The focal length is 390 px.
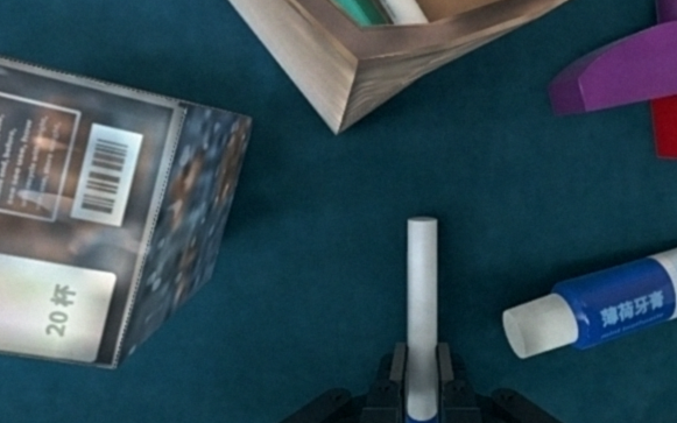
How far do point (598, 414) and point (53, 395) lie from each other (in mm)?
295

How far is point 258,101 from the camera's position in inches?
8.03

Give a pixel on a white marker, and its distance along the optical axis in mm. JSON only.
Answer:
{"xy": [423, 411], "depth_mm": 198}

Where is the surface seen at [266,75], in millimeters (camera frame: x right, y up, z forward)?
(-33, 71, 201)

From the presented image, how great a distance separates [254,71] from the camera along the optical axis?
0.201m

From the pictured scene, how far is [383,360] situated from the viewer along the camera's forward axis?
198mm

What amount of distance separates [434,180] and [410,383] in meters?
0.102

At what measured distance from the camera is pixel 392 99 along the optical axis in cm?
20.0

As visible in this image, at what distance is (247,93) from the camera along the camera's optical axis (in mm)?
204

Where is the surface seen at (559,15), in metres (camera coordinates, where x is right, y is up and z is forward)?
(0.125, 0.111, 0.184)

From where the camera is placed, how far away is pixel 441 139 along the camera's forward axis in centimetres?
20.2

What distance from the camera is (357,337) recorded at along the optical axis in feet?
0.738

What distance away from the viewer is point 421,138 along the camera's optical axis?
202 mm

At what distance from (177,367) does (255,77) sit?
15.1cm

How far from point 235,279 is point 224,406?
6.7 centimetres
